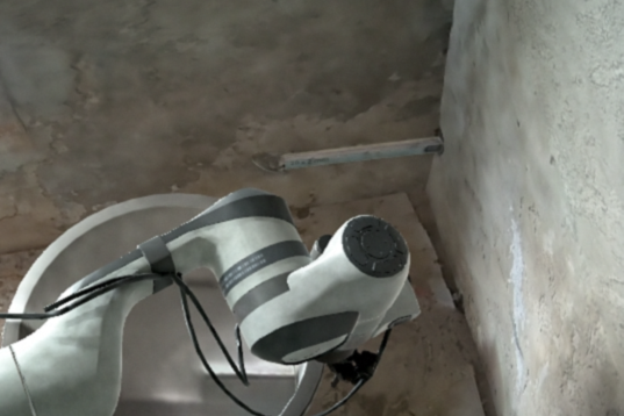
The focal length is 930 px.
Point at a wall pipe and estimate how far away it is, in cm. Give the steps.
Location: (332, 158)
Endpoints: (254, 163), (441, 149)
Apparent size = √((441 - 254)² + (163 - 149)²) = 188 px
True size ≈ 30.7 cm
Distance from the camera = focal length · true size / apparent size = 930 · 30.7 / 188 = 151.9 cm
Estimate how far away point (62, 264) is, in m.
1.415
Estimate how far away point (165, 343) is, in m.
1.538
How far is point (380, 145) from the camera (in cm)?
151.9
